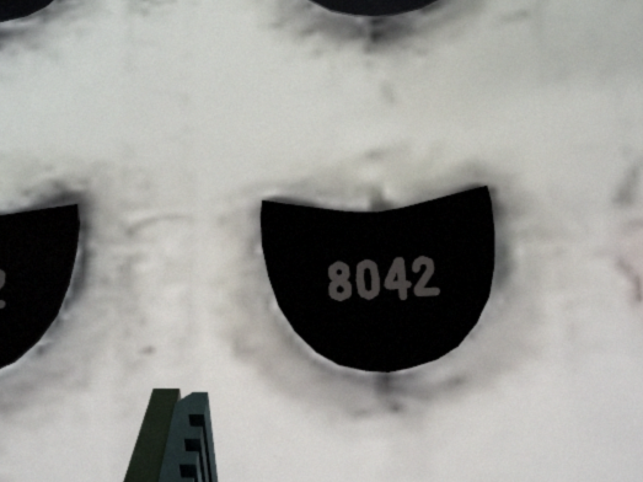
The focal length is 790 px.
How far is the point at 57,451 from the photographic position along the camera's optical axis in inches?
6.79

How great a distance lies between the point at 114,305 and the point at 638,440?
120 mm

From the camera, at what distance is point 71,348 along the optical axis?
0.582 feet

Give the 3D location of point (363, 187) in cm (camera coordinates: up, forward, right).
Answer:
(1.3, 18.6, 1.0)

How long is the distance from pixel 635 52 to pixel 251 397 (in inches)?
4.85

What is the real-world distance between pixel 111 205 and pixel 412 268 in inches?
2.80

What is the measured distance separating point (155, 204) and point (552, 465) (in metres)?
0.11

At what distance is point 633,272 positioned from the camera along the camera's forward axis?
0.18m

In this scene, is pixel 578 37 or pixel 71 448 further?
pixel 578 37

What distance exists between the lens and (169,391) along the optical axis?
0.10 metres

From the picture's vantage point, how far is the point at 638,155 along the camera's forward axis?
7.37 inches

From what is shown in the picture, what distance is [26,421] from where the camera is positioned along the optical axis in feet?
0.57

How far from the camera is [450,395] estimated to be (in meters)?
0.17

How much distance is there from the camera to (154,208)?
7.27 inches

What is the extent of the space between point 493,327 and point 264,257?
0.177 ft

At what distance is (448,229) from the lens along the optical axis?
7.10 inches

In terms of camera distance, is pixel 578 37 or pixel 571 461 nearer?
pixel 571 461

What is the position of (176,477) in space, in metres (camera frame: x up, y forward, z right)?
(-0.028, 0.092, -0.017)

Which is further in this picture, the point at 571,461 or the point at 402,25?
the point at 402,25

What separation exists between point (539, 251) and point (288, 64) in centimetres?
7.4

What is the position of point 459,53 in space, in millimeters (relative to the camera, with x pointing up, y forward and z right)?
(46, 193, 33)
